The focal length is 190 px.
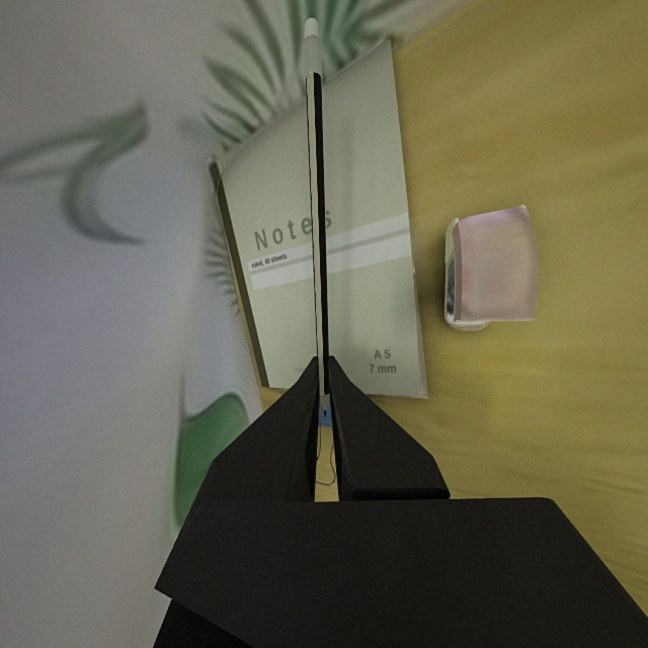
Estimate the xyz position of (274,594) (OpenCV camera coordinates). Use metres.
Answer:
(-0.007, 0.041, 0.028)

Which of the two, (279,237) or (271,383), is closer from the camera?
(279,237)

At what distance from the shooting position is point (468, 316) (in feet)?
0.26

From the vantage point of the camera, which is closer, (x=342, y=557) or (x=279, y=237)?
(x=342, y=557)

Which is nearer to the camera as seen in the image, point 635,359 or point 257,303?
point 635,359

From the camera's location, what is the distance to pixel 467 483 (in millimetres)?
136

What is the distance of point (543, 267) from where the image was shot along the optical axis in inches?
3.93

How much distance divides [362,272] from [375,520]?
12.3cm

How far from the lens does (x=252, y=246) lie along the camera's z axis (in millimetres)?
169

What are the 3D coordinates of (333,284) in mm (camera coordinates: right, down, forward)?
(7, -30, 143)

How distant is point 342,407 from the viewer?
0.198 ft

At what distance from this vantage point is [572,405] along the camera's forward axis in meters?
0.10

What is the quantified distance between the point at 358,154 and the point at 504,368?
16.1cm

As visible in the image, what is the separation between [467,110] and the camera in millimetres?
101

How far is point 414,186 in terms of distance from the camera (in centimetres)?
11.6

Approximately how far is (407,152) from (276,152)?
0.311 ft

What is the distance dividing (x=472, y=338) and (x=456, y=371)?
2.4 centimetres
